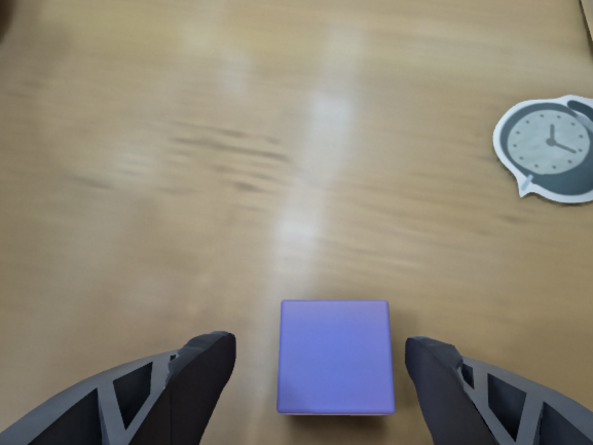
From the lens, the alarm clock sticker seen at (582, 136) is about 17.1 cm away.
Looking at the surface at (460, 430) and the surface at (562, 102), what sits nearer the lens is the surface at (460, 430).
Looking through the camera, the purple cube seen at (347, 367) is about 11.5 cm away.
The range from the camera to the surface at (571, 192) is 16.1 cm.
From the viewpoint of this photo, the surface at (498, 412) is 8.4 cm away.
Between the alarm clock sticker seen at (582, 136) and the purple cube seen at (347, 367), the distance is 13.4 cm.
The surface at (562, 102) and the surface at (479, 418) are 15.7 cm apart.
